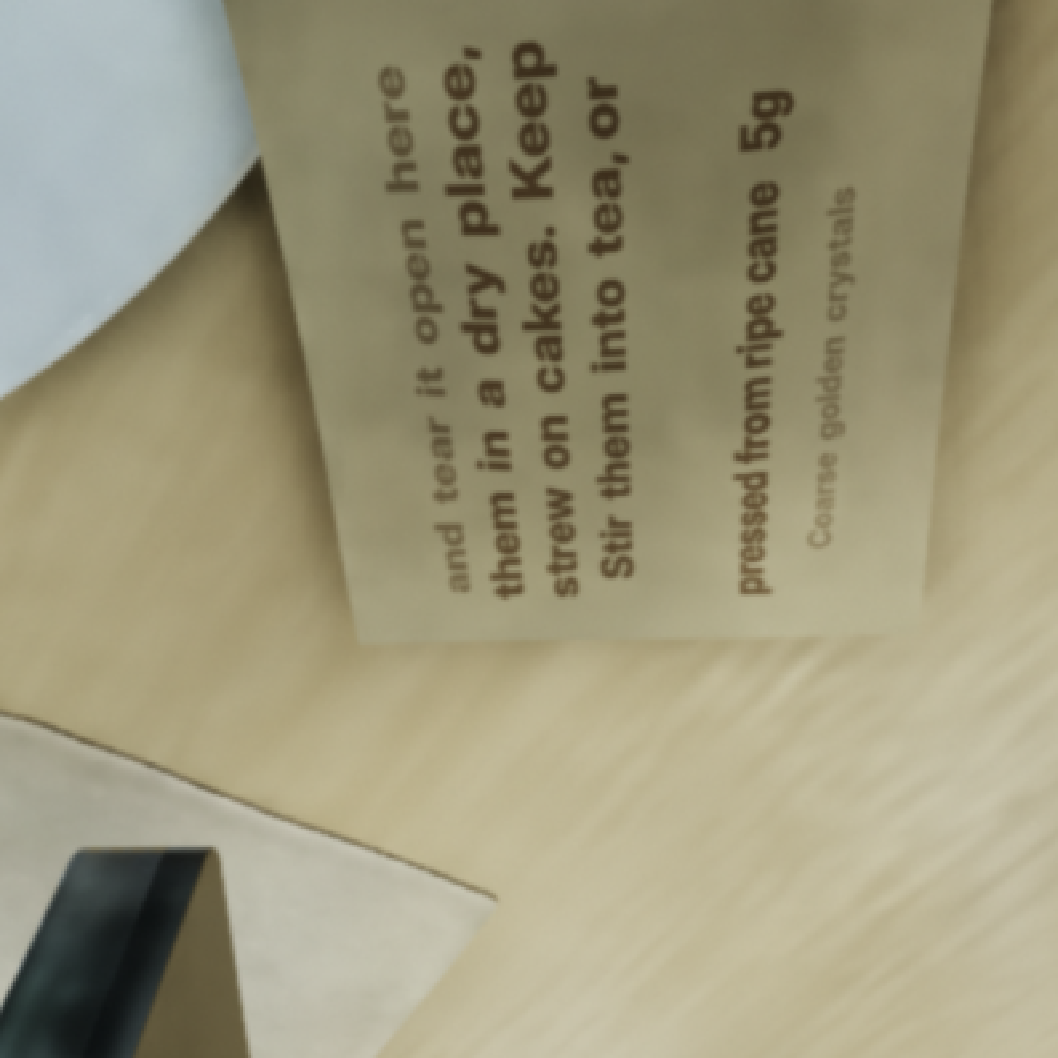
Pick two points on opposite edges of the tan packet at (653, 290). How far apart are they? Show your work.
Actual span ≈ 4.5 cm
Opposite edges: (298, 322), (956, 263)
Span in pixels = √((956 - 298)² + (322 - 263)²) = 661 px
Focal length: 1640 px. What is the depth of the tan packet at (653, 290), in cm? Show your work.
Depth = focal length × actual span / span in pixels = 1640 × 4.5 / 661 = 11.2 cm
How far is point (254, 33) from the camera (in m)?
0.096
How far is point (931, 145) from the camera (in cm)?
10.5
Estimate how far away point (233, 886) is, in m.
0.158
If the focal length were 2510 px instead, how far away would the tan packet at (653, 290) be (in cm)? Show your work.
Depth = focal length × actual span / span in pixels = 2510 × 4.5 / 661 = 17.1 cm
